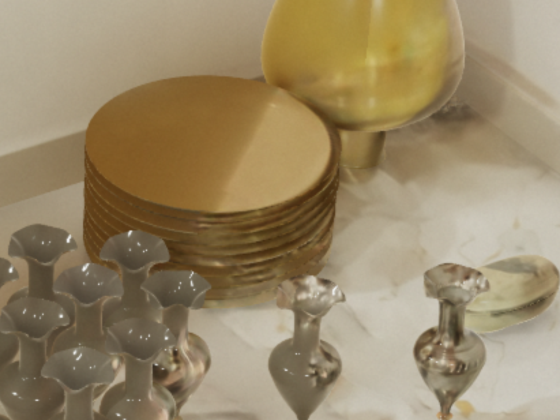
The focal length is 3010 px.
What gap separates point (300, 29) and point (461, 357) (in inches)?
25.70

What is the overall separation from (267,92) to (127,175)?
27.8 centimetres

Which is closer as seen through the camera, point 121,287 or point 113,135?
point 121,287

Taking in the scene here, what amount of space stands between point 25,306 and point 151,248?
0.195 meters

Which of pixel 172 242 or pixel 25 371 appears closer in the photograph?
pixel 25 371

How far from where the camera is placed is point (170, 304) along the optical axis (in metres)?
3.516

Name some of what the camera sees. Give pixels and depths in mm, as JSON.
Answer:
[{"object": "standing vase", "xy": [447, 371], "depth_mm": 3534}]

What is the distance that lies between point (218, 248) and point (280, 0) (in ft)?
1.338

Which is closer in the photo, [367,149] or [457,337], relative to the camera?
[457,337]

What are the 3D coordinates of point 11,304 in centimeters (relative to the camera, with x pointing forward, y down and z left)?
(345.4, 10.9, 30.8)

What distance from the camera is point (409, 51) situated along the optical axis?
3982mm

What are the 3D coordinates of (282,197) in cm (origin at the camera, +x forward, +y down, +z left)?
(382.0, -1.6, -0.3)

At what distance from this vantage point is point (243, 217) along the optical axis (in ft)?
12.493

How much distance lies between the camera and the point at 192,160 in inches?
152.87

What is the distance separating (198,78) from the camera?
4052mm

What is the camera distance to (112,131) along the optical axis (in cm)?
393.4

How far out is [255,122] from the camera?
13.009 feet

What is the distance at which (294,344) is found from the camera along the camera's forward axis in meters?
3.513
